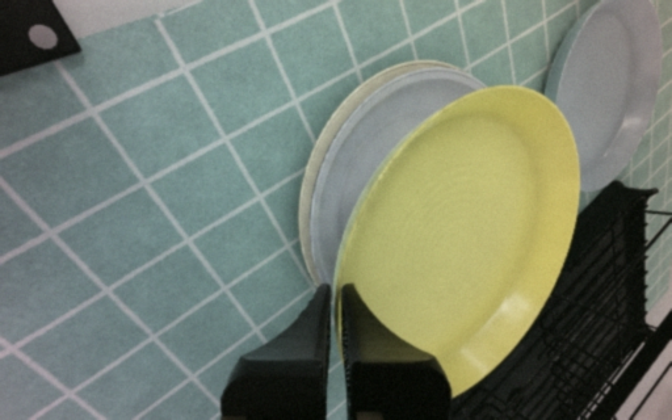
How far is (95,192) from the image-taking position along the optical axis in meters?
0.17

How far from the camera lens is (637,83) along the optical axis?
38.5 cm

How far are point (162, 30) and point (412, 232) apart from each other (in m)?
0.16

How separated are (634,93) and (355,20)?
0.37 meters

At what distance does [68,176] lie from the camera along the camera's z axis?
0.547 feet

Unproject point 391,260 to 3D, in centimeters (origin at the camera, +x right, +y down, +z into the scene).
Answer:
(3.0, 2.7, 18.9)

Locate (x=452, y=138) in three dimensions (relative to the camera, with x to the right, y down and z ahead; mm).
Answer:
(62, -38, 184)

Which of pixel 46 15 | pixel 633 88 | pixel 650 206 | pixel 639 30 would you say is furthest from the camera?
pixel 650 206

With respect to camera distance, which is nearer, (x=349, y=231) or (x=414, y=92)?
(x=349, y=231)

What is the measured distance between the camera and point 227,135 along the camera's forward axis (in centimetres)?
19.7

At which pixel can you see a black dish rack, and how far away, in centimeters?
(647,357), 27.2 centimeters

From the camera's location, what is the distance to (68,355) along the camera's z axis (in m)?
0.19

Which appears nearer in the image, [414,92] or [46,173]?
[46,173]

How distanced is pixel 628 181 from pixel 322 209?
459mm

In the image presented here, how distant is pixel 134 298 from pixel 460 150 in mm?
199

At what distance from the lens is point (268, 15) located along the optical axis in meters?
0.19

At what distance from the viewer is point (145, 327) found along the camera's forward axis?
0.20m

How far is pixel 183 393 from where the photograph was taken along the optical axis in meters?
0.22
